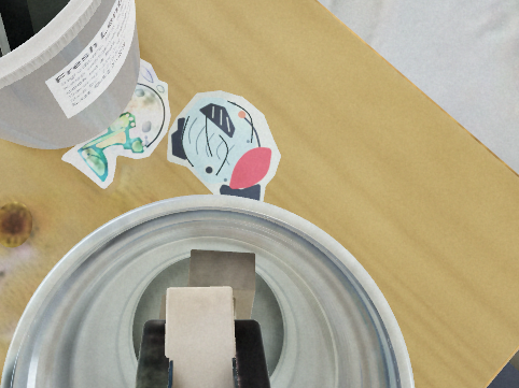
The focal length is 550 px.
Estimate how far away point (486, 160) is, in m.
0.26
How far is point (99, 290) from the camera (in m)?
0.17
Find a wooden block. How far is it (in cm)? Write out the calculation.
Pixel: (187, 333)
Endpoints: (164, 340), (234, 340)
Size in the image = 234 − 164 = 70 px
Actual size ≈ 1.4 cm
Depth = focal length × actual size / size in the image = 550 × 1.4 / 70 = 11.0 cm
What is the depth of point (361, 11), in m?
0.90
